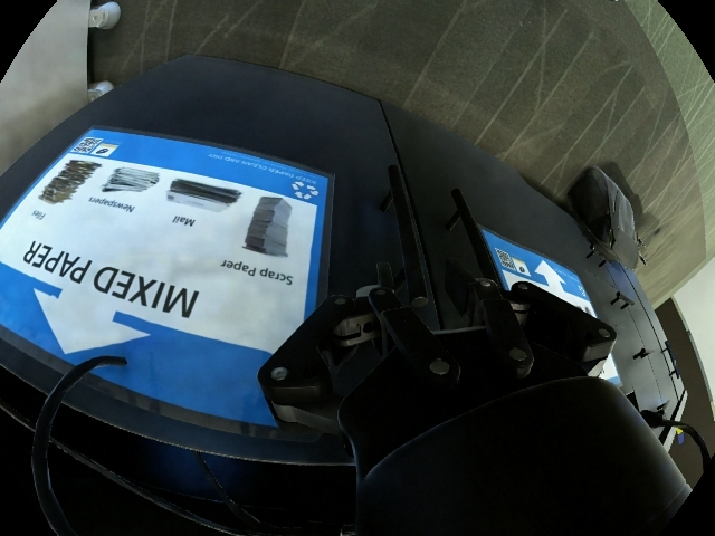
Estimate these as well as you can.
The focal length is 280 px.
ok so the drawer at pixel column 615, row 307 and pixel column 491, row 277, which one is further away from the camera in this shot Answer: The drawer at pixel column 615, row 307 is farther.
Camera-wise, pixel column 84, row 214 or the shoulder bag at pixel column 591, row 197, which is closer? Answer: Pretty sure it's pixel column 84, row 214.
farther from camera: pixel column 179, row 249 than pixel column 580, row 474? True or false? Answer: true
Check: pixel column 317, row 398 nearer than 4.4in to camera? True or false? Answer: true
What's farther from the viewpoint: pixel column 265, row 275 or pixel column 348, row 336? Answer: Pixel column 265, row 275, I'd say.
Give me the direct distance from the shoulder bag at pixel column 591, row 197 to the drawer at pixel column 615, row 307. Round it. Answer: approx 17in
